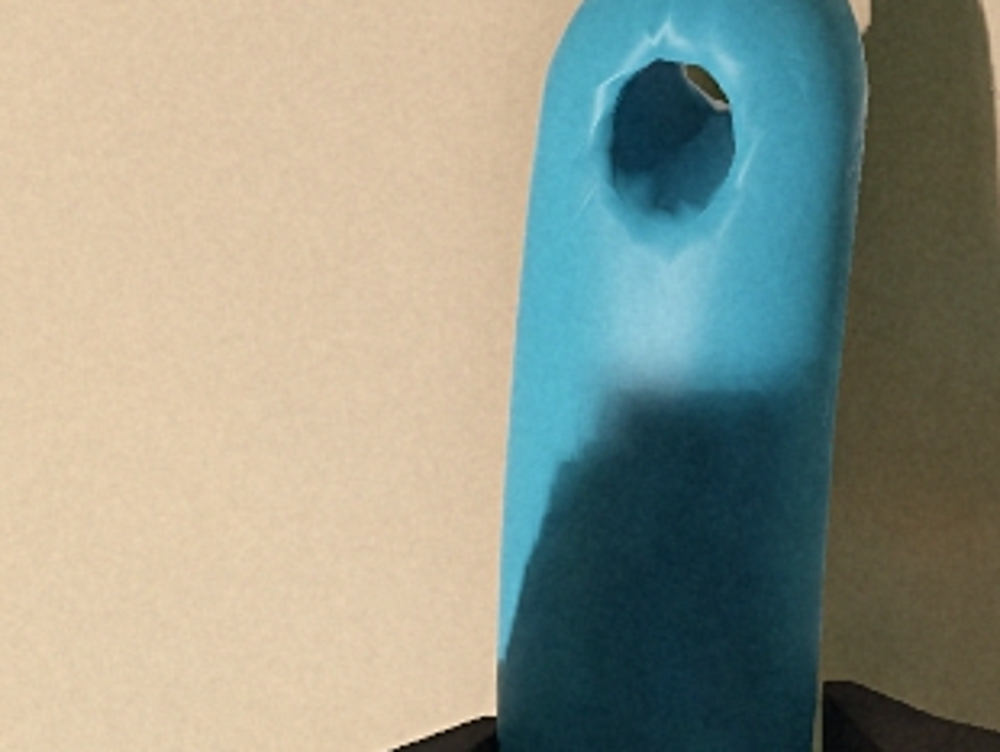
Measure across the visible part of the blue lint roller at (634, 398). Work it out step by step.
Physical size ~ 2.5 cm
Edge pixels: (509, 388), (835, 415)
Apparent size = sqrt((835 - 509)**2 + (415 - 388)**2) = 327 px
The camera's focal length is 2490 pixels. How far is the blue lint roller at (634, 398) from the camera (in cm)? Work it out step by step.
Depth = focal length * physical size / apparent size = 2490 * 2.5 / 327 = 19.0 cm
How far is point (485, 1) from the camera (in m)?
0.214
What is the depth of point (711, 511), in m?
0.187
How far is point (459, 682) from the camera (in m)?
0.264
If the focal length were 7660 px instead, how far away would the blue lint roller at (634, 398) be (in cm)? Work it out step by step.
Depth = focal length * physical size / apparent size = 7660 * 2.5 / 327 = 58.6 cm
